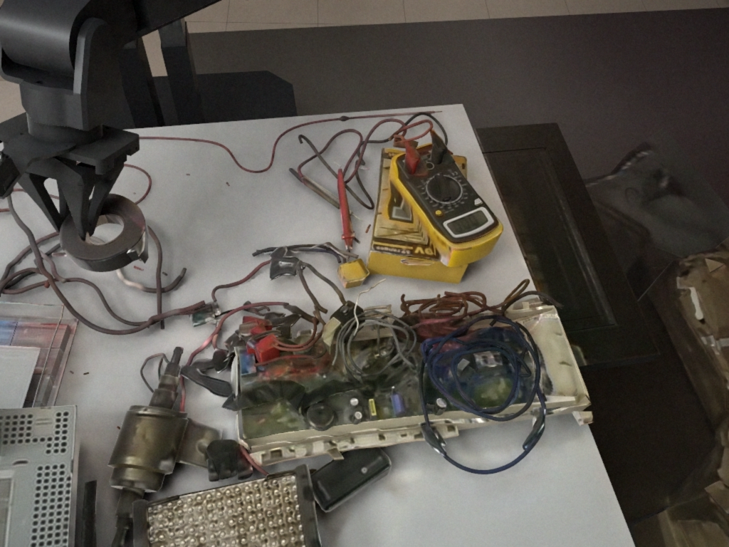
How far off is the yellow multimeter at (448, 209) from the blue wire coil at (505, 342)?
15.5 cm.

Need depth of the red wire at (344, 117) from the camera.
83.6 cm.

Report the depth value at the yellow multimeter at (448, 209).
66.6 cm.

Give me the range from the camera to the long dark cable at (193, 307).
64.5 cm.

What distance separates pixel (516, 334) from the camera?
62.7 cm.

